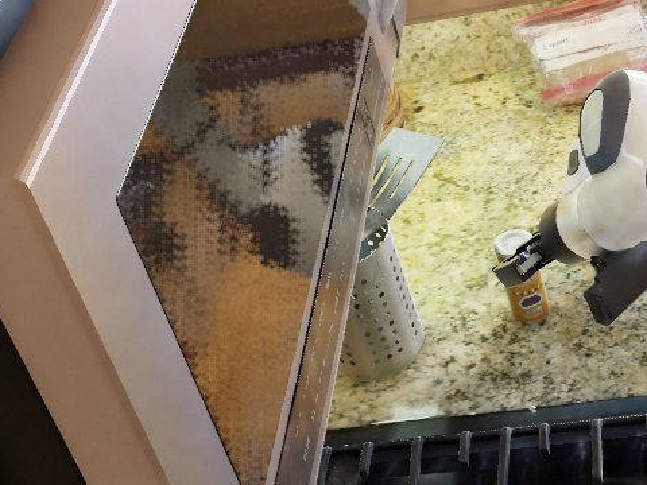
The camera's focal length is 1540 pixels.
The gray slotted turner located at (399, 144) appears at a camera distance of 186 cm.
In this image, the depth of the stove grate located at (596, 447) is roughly 164 cm.
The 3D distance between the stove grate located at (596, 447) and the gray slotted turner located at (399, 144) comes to 45 cm.
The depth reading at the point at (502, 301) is 191 cm.
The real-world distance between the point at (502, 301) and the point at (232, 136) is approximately 106 cm.
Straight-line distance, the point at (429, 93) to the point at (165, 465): 164 cm.
